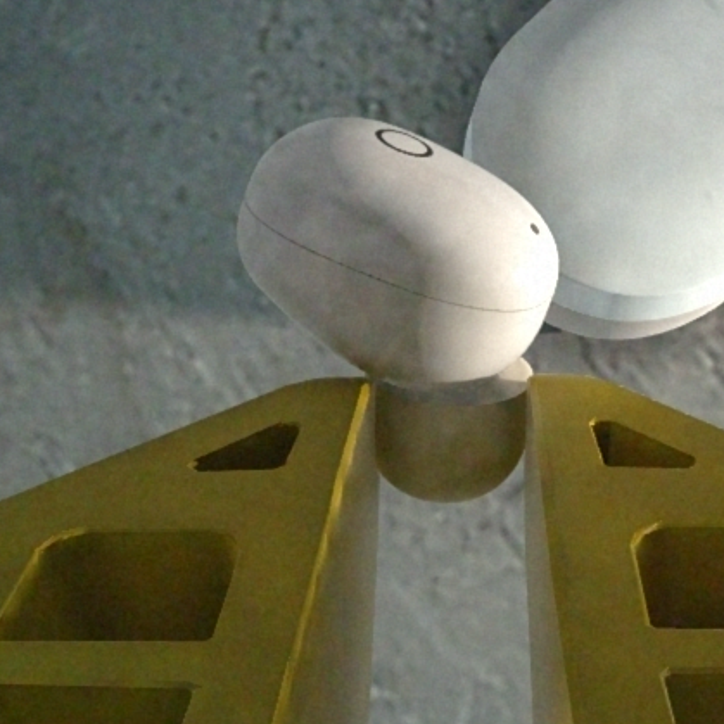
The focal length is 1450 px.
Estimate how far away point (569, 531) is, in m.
0.077
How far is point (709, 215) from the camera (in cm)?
16.6
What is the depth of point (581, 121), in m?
0.168
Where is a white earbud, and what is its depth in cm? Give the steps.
Pixel: (481, 273)
Endpoints: (314, 122), (525, 443)
Span in the image = sqrt((525 - 314)^2 + (443 - 122)^2) = 384 px
Real span: about 2.6 cm
Depth = focal length * real span / span in the image = 1450 * 2.6 / 384 = 9.8 cm
